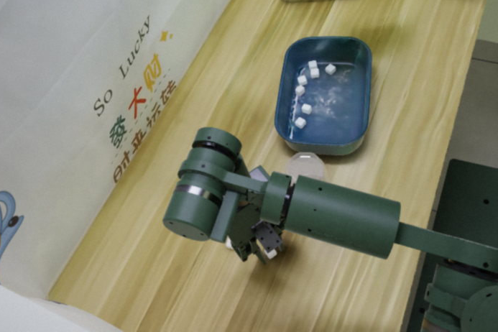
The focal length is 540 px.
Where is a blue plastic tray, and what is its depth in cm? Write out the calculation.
Position in the image: (351, 60)
Endpoints: (278, 91), (370, 97)
Size in pixels = sqrt((370 - 278)^2 + (97 - 91)^2) = 92 px
Actual size ≈ 16.9 cm
Distance from the camera = focal length * actual size / size in pixels = 540 * 16.9 / 92 = 99.2 cm
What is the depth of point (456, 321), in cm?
52.4
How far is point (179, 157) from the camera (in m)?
1.081
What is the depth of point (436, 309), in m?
0.543
